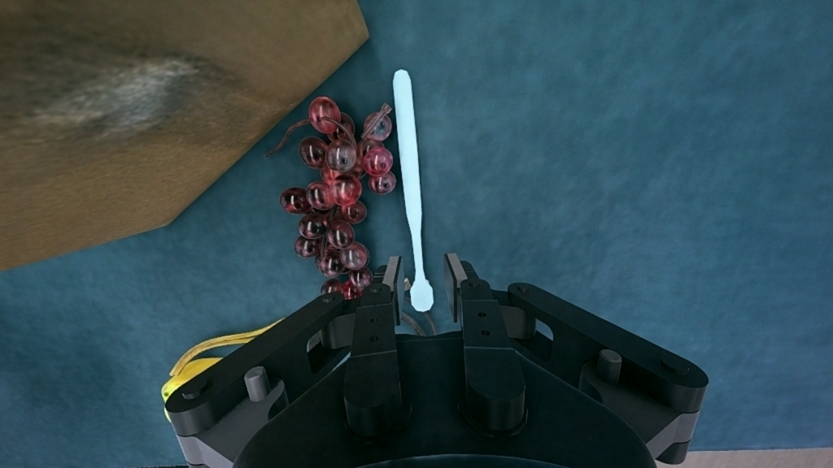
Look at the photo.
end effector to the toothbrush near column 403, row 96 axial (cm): 7.7
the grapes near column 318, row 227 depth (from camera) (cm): 17.9
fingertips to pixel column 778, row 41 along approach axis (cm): 8.2
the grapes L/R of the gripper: left
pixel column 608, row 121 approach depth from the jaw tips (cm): 8.2
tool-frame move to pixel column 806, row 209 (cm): right by 31.8; up by 2.1; forward by 8.0
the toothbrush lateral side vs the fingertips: left
